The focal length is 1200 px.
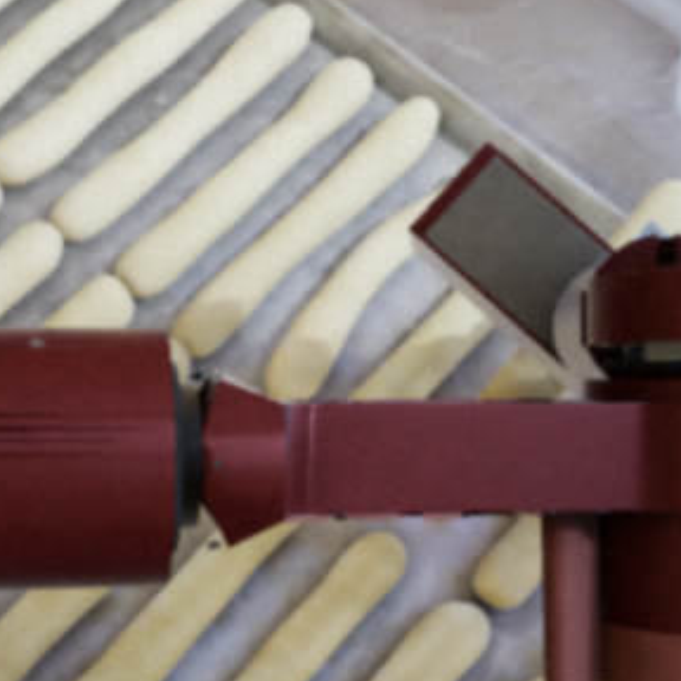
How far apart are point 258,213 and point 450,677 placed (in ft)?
0.955

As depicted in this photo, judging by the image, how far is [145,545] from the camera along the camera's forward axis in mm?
250

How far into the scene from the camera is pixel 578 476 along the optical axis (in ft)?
0.916

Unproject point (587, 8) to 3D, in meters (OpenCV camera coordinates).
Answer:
(0.163, -0.220, 0.813)

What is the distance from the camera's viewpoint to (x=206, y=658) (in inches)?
23.50

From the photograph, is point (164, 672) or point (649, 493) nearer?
point (649, 493)

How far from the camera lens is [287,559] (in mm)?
625

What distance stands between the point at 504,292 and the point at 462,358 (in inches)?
8.91

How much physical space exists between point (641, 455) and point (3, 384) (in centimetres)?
14.5

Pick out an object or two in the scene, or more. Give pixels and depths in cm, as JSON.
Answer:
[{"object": "pale yellow dough stick", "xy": [381, 254], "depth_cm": 68.1}]

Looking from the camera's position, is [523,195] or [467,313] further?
[467,313]

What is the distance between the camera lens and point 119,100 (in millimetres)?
725

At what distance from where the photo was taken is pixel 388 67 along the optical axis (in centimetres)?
75.1

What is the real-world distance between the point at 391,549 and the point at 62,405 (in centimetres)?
38.4

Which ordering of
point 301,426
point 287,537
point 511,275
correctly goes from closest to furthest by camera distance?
point 301,426
point 511,275
point 287,537

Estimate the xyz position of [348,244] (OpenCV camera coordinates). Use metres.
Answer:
(0.005, -0.056, 0.711)

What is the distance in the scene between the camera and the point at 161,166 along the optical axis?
27.67 inches

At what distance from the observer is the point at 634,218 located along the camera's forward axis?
2.056 feet
